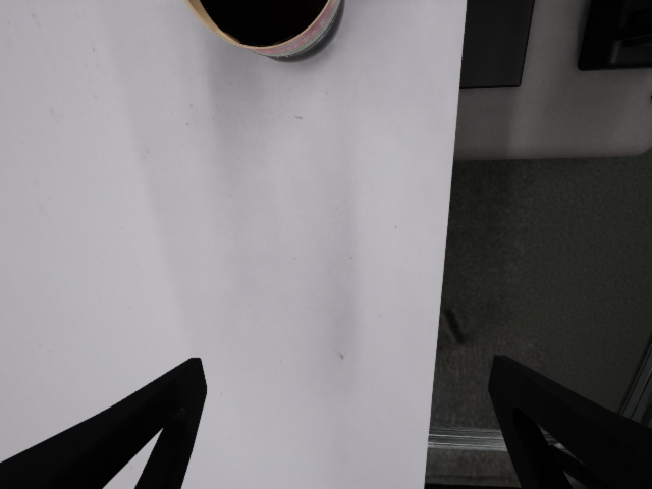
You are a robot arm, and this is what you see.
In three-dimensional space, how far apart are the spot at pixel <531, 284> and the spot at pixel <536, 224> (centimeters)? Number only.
18.7
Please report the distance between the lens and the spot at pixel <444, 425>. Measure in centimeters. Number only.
126.4
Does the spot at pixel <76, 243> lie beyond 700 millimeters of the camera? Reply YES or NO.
NO.
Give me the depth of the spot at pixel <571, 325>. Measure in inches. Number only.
42.1
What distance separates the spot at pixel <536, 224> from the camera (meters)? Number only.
0.951
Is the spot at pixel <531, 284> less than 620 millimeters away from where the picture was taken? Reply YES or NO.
NO.
